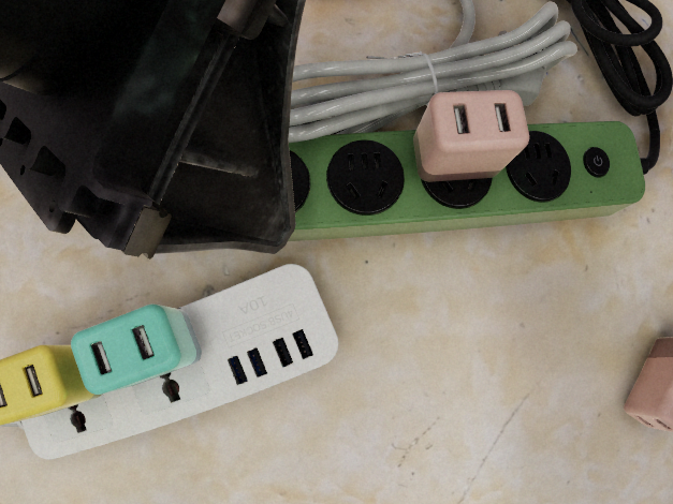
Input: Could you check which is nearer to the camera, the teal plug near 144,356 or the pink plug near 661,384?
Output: The teal plug
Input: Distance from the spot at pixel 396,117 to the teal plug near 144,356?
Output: 170mm
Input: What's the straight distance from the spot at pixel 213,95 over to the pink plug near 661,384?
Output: 258mm
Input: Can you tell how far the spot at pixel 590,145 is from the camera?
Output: 263mm
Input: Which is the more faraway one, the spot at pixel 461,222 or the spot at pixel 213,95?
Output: The spot at pixel 461,222
